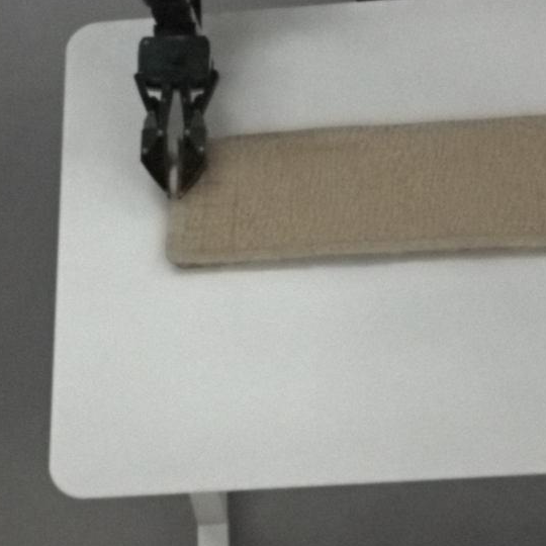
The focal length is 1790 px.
The camera depth at the spot at pixel [397, 16] is 2.05 metres.
The camera's distance to the long brown towel near [531, 186] comes out to 1.90 metres.
The depth of the spot at pixel [217, 403] is 1.81 metres.
The distance separating the long brown towel near [531, 186] and the spot at pixel [25, 280] is roughly 1.15 metres.
The extra depth of the spot at pixel [25, 280] over the spot at pixel [122, 168] is 0.86 metres.
The range from the camera to the spot at pixel [374, 237] is 1.88 metres.
The camera's distance to the spot at pixel [168, 28] comes out to 1.94 metres.
